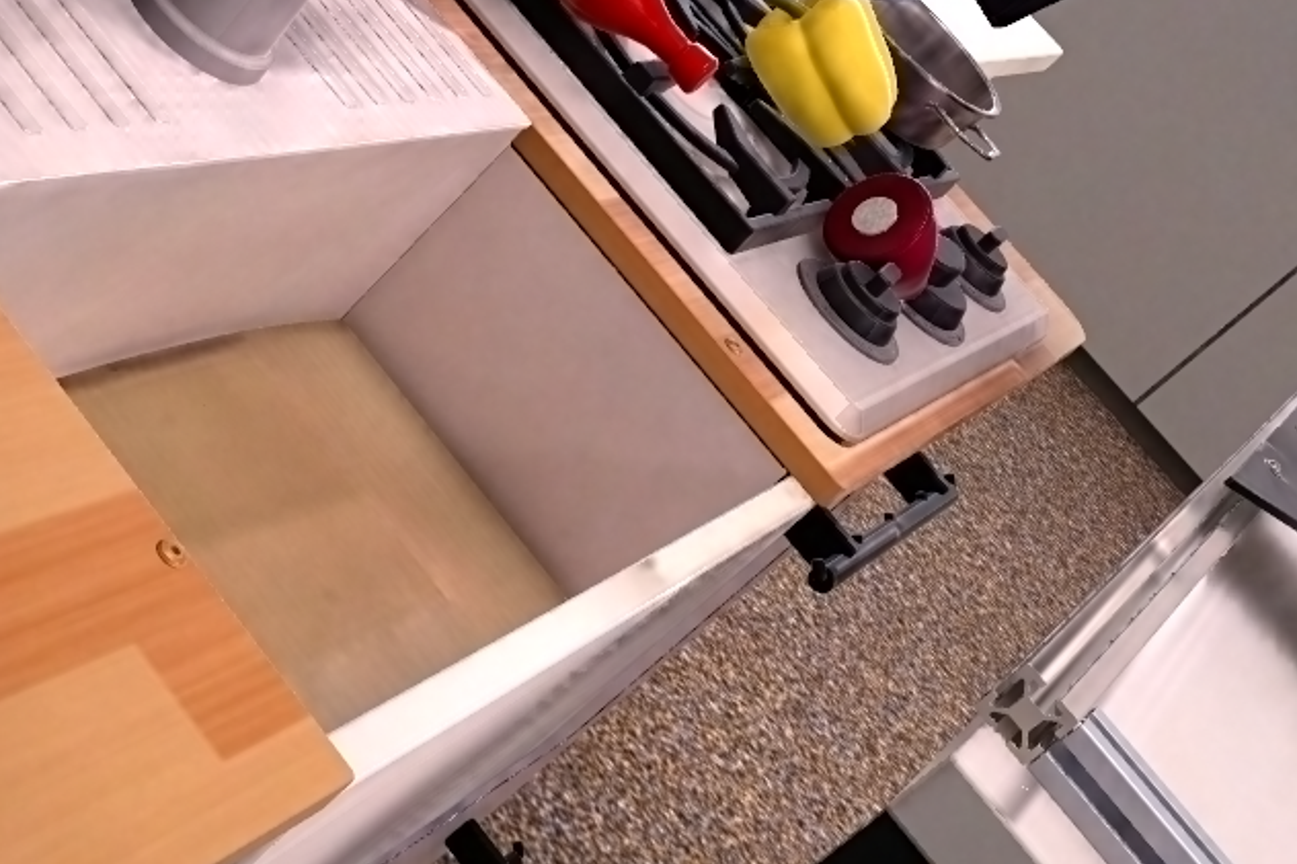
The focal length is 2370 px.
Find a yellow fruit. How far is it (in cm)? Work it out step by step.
Location: (826, 93)
Endpoints: (763, 84), (884, 37)
Span in the image = sqrt((884 - 763)^2 + (84 - 37)^2) = 130 px
Real span ≈ 5.1 cm
Distance from the camera = focal length * real span / span in the image = 2370 * 5.1 / 130 = 93.0 cm
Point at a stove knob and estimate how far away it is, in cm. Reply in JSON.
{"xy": [850, 282], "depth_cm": 84.1}
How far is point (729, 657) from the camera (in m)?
1.853
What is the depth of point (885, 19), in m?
1.053
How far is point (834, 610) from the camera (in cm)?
204.9
